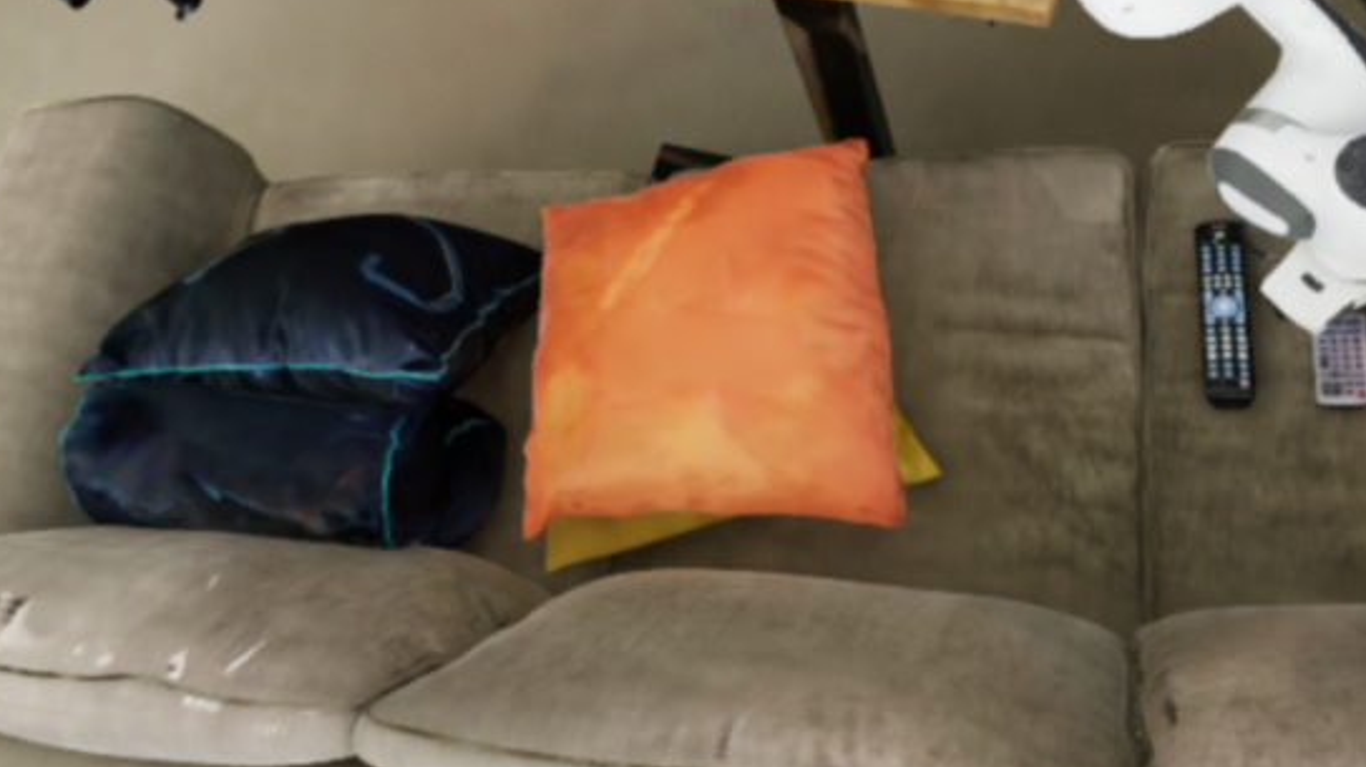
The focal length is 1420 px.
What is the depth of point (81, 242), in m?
1.77
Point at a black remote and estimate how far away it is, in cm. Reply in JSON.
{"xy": [1228, 275], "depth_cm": 148.3}
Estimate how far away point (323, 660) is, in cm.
123.0
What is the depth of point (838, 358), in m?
1.42
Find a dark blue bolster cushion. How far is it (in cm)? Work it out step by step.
Position in the image: (373, 494)
Edges: (58, 451), (502, 479)
Apparent size = √((502 - 58)² + (479 - 451)²) = 445 px
Actual size ≈ 48.7 cm
Distance = focal length × actual size / apparent size = 1420 × 48.7 / 445 = 155.4 cm
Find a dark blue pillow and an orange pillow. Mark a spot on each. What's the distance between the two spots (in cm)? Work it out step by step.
Dark blue pillow: pixel (262, 325), depth ≈ 150.8 cm
Orange pillow: pixel (725, 406), depth ≈ 141.7 cm
Gap in the image plane ≈ 48.6 cm
Depth gap = 150.8 - 141.7 = 9.1 cm
Distance = √(gap in the image plane² + depth gap²) = √(48.6² + 9.1²) = 49.4 cm
